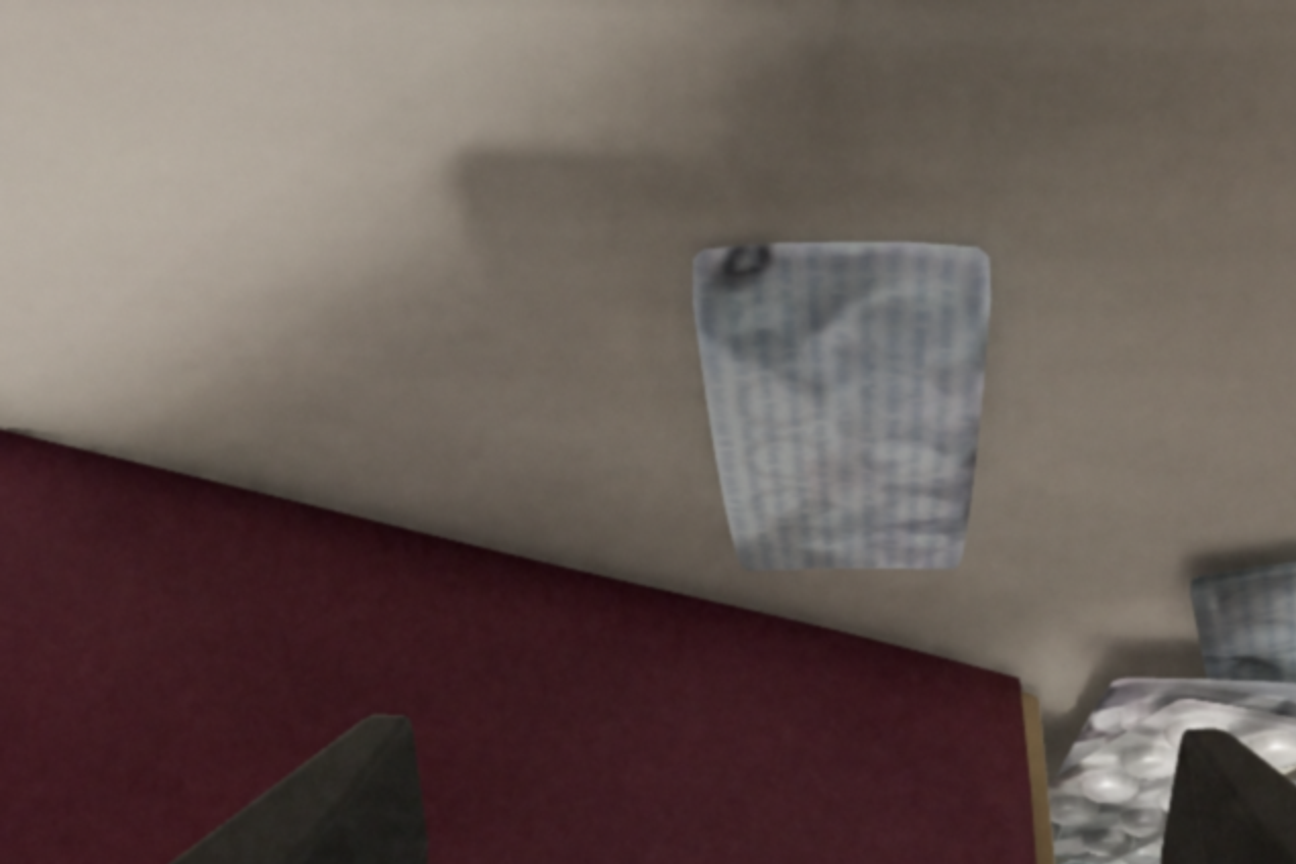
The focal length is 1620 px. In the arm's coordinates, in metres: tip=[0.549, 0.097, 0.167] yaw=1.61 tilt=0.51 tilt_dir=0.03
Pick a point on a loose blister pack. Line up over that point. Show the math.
Loose blister pack: pixel (891, 459)
Going straight down, the gripper lands at: (808, 62)
Error right in the image ≈ 0.011 m
Error up in the image ≈ -0.065 m
Image right, in the arm's axes = (cos(yaw), sin(yaw)) = (cos(1.61), sin(1.61)) = (-0.039, 0.999)
Image up, in the arm's axes = (-sin(yaw), cos(yaw)) = (-0.999, -0.039)
Move = error right × image right + error up × image up = 0.011 × (-0.039, 0.999) + (-0.065) × (-0.999, -0.039) = (0.065, 0.014) m
Goal = tip + move = (0.549, 0.097) + (0.065, 0.014) = (0.614, 0.111) m
Length of the move = √(0.065² + 0.014²) = 0.066 m
Lined up before the move (within 0.02 m)? 0.066 ≥ 0.02, so no
